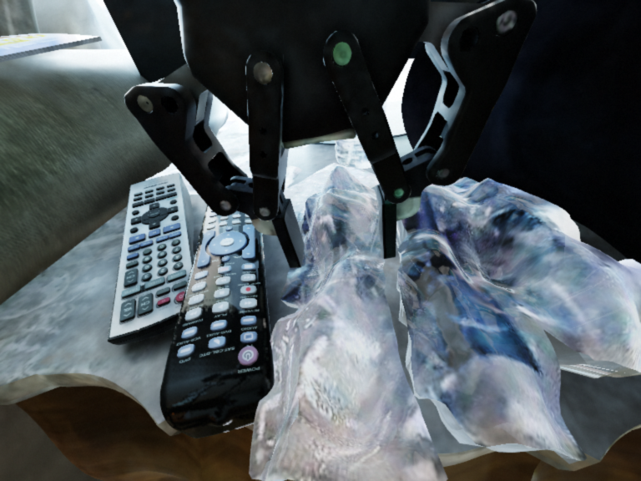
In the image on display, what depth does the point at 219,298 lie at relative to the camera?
134mm

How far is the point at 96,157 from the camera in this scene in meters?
0.264

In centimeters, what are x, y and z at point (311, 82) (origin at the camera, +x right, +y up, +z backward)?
(-0.3, 5.5, -8.5)

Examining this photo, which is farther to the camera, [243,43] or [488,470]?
[488,470]

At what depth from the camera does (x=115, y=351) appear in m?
0.147

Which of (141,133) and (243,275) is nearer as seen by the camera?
(243,275)

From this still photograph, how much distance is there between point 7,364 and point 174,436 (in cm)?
11.4

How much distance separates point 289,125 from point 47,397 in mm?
250

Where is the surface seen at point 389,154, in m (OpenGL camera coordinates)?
(0.027, 0.034, -0.096)

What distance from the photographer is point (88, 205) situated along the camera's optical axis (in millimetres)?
253

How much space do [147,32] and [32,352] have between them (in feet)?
1.287

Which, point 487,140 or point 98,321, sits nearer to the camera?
point 487,140

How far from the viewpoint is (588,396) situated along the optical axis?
0.352 feet

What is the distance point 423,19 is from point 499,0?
0.022 m

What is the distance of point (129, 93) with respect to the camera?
0.290ft

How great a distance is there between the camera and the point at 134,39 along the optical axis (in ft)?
1.084

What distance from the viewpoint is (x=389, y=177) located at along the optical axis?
4.14 inches
